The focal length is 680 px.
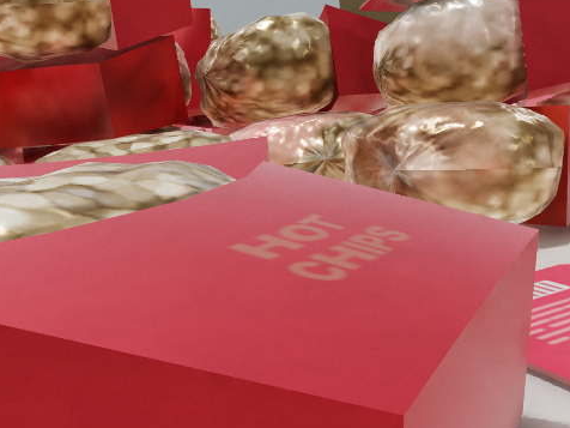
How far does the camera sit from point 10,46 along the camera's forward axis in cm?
25.0

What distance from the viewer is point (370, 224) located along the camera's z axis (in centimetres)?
8.5

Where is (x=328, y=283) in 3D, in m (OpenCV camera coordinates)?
(0.004, 0.007, 0.065)

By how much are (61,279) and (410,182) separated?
0.151 meters

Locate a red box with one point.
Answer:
(455, 29)

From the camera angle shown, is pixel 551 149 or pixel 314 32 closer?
pixel 551 149

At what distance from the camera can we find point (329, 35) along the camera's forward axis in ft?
0.887

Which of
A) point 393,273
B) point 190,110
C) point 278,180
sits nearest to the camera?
point 393,273

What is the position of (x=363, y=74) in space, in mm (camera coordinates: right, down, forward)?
(32, -57, 279)

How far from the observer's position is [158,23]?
0.918 ft

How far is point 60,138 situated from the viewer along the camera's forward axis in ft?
0.870

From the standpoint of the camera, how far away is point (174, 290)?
6.1cm

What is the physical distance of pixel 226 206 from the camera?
85mm

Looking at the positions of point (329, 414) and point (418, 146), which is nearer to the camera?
point (329, 414)

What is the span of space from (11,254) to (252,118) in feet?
0.746

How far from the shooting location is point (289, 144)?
0.254 metres

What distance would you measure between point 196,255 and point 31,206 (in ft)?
0.082

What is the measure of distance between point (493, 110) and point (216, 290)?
0.157m
